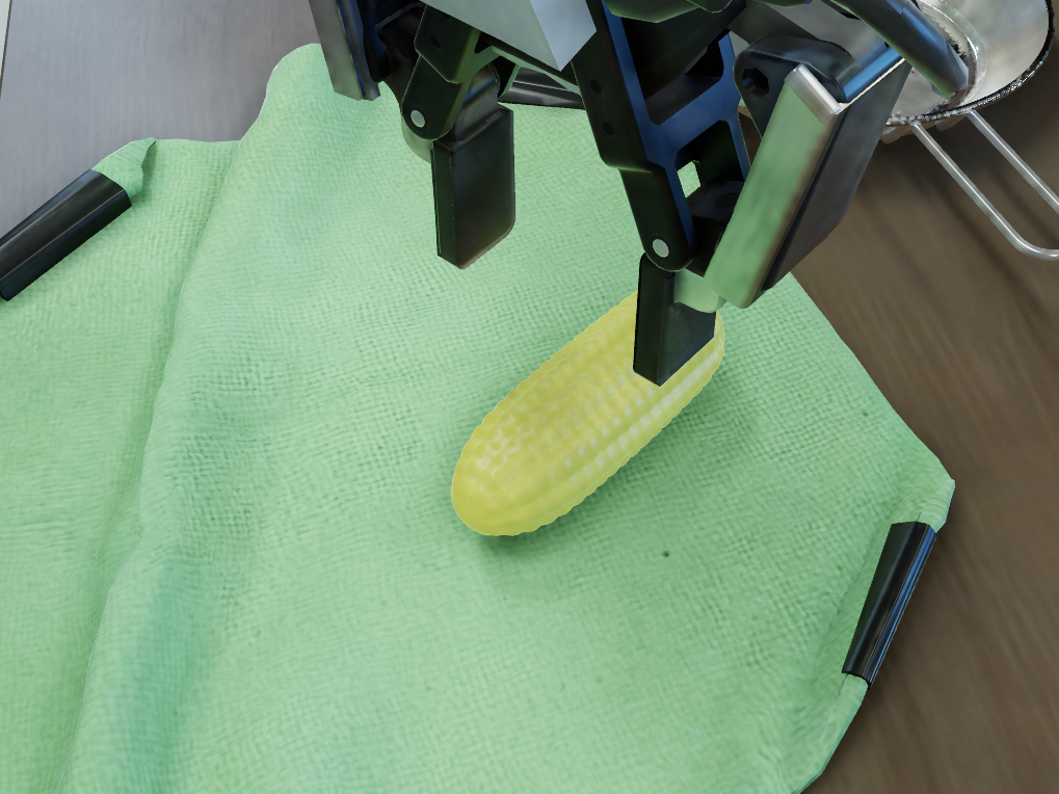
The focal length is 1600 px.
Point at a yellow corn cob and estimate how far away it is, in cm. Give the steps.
Location: (505, 457)
Opposite edges: (543, 362), (628, 461)
Apparent size = sqrt((628 - 543)^2 + (461 - 362)^2) = 130 px
Real size ≈ 3.3 cm
Distance = focal length * real size / apparent size = 1600 * 3.3 / 130 = 40.6 cm
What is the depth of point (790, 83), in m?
0.272
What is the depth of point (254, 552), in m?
0.392
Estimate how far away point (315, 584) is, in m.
0.385
